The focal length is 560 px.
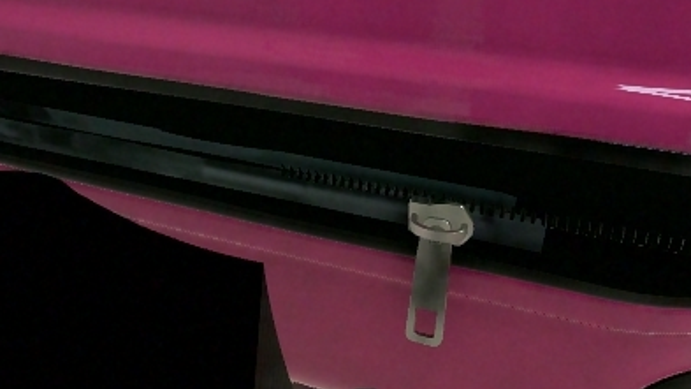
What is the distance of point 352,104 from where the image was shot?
11.9cm

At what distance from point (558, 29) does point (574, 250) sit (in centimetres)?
4.8

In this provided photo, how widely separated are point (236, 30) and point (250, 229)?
55mm

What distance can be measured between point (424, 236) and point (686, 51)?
60 millimetres

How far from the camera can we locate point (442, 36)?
0.109 metres

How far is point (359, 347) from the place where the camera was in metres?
0.177

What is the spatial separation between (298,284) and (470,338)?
52mm

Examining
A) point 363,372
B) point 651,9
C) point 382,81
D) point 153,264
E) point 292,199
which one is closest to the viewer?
point 153,264

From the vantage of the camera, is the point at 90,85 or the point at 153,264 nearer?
the point at 153,264

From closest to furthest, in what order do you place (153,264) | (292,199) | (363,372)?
(153,264), (292,199), (363,372)

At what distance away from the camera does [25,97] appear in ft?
0.508

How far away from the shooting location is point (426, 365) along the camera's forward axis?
17.0 centimetres

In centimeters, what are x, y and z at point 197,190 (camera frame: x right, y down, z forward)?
(-3.9, -0.1, 15.3)

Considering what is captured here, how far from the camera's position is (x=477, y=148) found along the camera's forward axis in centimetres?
11.3

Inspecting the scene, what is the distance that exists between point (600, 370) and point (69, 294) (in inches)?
6.03

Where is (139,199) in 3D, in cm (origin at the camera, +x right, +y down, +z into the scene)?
(-5.9, 0.1, 16.4)

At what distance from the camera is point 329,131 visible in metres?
0.125

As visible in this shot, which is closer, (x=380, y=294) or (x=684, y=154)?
(x=684, y=154)

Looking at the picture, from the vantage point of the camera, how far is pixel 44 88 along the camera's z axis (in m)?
0.151

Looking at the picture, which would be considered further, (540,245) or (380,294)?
(380,294)

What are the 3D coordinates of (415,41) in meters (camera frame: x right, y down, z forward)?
(0.014, -0.031, 0.111)

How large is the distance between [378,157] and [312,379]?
0.353 ft

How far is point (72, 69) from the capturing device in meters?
0.144
